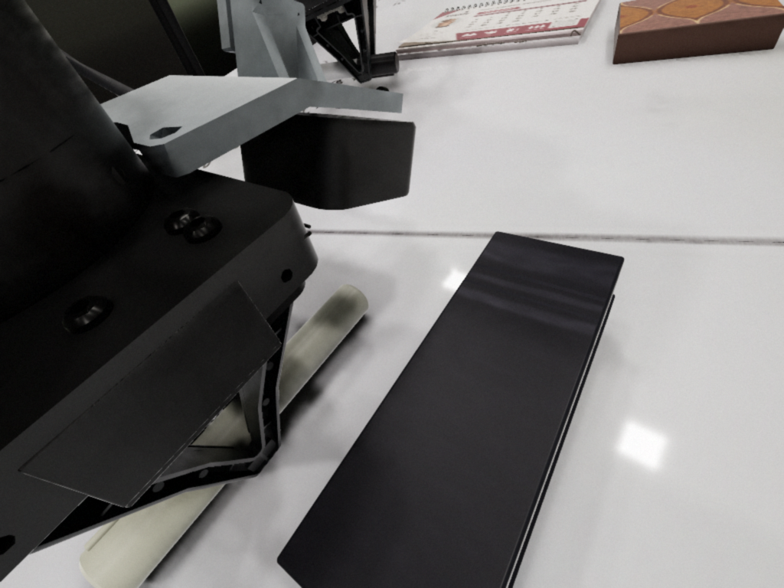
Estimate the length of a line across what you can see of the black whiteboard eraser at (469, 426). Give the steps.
Real span ≈ 4.3 cm
Endpoints: (397, 378), (550, 481)
Apparent span = √((550 − 397)² + (481 − 378)²) = 184 px
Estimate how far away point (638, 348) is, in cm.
13.4
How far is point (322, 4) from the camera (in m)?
0.32
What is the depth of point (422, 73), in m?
0.40
